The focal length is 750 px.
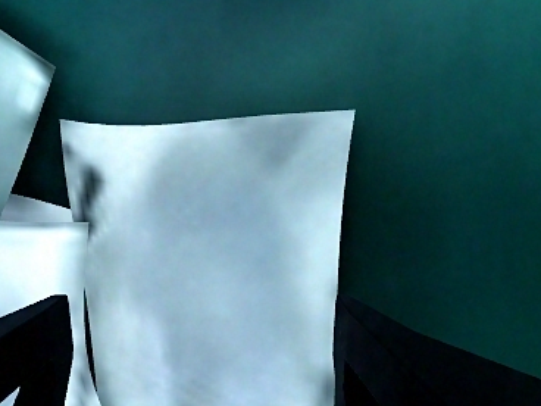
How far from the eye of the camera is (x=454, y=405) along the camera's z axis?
3.14 inches

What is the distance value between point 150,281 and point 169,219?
0.049 feet

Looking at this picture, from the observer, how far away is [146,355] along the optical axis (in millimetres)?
163

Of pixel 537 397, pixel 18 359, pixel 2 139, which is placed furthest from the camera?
pixel 2 139

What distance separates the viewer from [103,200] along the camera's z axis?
0.15 m

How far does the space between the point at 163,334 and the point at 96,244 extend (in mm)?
24

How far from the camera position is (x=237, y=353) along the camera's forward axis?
162 mm

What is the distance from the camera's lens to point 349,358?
5.15 inches

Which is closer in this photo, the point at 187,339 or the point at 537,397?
the point at 537,397

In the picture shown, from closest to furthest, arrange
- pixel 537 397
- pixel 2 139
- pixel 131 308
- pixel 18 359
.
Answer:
pixel 537 397
pixel 18 359
pixel 2 139
pixel 131 308

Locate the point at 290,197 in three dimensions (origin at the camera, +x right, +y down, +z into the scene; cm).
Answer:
(0.4, -0.1, 15.1)

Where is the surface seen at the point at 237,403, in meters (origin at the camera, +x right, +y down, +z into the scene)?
(-0.007, 0.045, 0.168)

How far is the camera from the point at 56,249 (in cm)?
14.3

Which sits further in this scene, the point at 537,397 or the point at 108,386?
the point at 108,386

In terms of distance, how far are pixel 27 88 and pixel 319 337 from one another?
0.264 ft

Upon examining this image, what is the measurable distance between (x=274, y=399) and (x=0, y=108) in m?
0.09

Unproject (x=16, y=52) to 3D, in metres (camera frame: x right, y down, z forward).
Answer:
(-0.045, -0.027, 0.131)

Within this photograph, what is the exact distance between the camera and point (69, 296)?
0.486 feet

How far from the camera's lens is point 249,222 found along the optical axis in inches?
5.92

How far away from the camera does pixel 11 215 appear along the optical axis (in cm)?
15.2

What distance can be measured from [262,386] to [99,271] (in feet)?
0.14

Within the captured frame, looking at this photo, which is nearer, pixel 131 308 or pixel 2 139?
pixel 2 139

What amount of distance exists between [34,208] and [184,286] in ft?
0.11
